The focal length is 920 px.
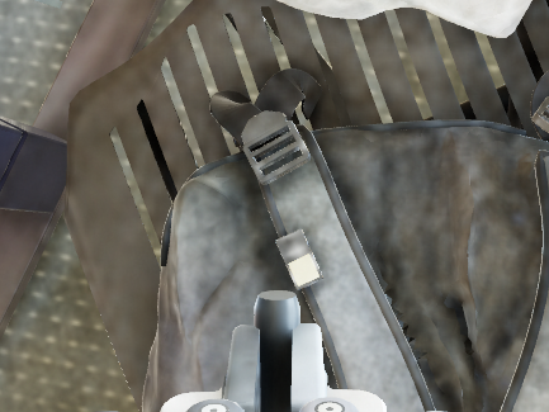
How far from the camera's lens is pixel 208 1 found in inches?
23.88

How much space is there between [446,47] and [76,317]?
503 mm

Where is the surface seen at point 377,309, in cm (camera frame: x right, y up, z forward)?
(5.7, -5.8, 51.3)

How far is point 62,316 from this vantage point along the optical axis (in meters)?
1.03

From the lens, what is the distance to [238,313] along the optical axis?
1.731 ft

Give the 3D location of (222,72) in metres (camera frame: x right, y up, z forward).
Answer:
(-0.035, 0.089, 0.618)

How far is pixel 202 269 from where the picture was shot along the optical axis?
53.3cm

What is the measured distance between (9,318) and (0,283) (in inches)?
1.74

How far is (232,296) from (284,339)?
0.32 metres

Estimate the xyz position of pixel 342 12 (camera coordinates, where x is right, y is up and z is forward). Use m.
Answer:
(0.041, 0.118, 0.557)

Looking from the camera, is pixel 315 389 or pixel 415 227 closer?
pixel 315 389

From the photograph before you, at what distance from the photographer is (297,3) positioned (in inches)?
21.53

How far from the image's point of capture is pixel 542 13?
59.2cm

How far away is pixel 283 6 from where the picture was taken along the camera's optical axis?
1.984 ft

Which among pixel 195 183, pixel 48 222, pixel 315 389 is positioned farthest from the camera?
pixel 48 222

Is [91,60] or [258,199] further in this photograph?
[91,60]

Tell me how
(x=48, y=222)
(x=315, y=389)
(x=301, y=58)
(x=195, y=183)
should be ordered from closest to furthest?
(x=315, y=389)
(x=195, y=183)
(x=301, y=58)
(x=48, y=222)

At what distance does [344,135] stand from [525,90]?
5.44 inches

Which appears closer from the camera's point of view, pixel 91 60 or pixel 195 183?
pixel 195 183

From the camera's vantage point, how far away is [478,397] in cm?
52.8

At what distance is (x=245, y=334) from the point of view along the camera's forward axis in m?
0.21

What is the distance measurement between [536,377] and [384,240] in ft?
0.38

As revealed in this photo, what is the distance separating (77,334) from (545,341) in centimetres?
65.5
